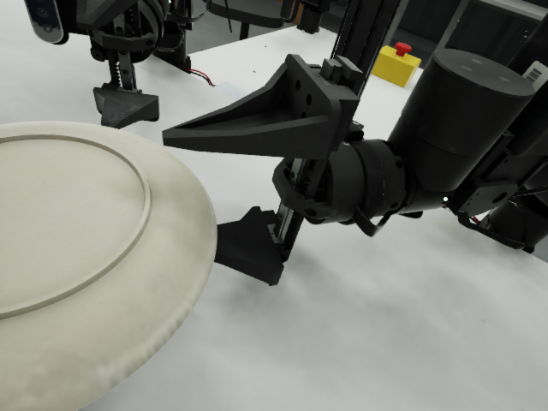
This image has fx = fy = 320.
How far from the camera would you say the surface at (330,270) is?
309 millimeters

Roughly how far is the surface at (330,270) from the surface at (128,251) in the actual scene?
202 millimeters

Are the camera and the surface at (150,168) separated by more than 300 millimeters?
no

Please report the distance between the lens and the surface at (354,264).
321 millimeters

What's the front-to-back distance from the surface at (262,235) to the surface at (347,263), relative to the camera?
74 millimeters

